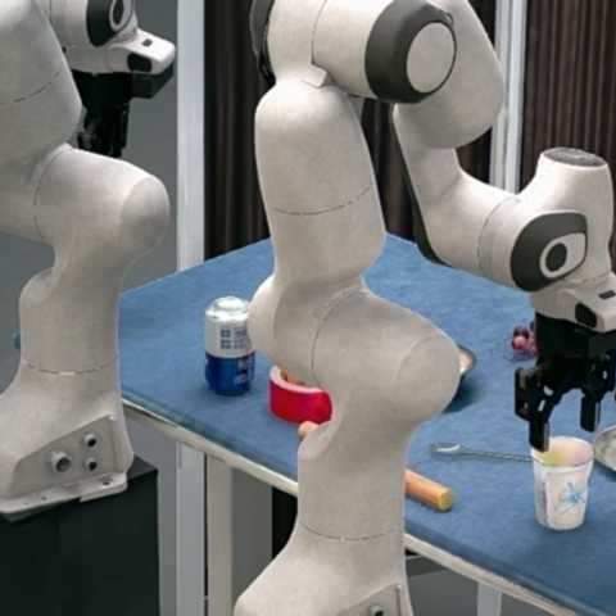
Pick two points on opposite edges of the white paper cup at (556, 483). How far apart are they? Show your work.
Physical span ≈ 10.5 cm
Edges: (548, 527), (566, 436)
Span in the image = sqrt((566 - 548)^2 + (527 - 436)^2) = 93 px
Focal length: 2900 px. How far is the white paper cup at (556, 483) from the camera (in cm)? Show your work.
Distance = focal length * physical span / span in the image = 2900 * 10.5 / 93 = 327.4 cm
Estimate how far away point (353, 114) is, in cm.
276.0
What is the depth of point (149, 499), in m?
3.39
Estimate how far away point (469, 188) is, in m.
3.10
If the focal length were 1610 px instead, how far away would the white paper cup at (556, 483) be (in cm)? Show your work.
Distance = focal length * physical span / span in the image = 1610 * 10.5 / 93 = 181.8 cm
